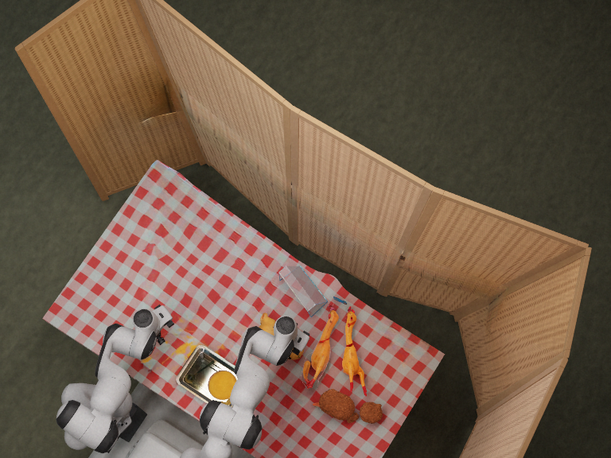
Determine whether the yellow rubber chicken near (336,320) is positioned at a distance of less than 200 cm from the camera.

No

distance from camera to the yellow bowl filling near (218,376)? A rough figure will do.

It's about 442 cm away.

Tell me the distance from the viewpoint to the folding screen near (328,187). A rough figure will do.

I'd estimate 424 cm.

